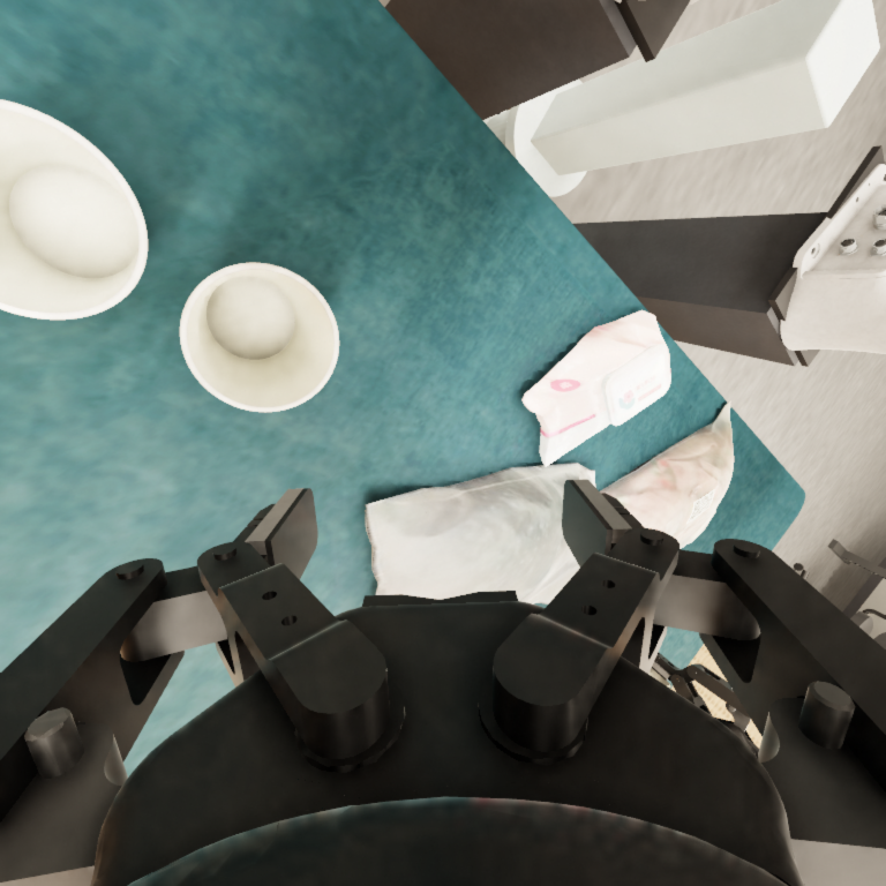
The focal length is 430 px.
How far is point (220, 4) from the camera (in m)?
0.217
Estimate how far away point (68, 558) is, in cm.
28.4
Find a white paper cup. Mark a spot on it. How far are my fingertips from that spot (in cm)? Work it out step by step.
Where the fingertips would meet: at (439, 502), depth ≈ 15.3 cm
White paper cup: at (262, 322), depth ≈ 27.7 cm
Ahead = object depth − fingertip depth = 27.7 − 15.3 = 12.4 cm
Right of the fingertips ≈ -11.6 cm
Down from the fingertips ≈ -9.9 cm
Total distance = √(ahead² + right² + down²) = √(12.4² + (-11.6)² + (-9.9)²) = 19.7 cm
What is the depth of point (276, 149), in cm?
25.0
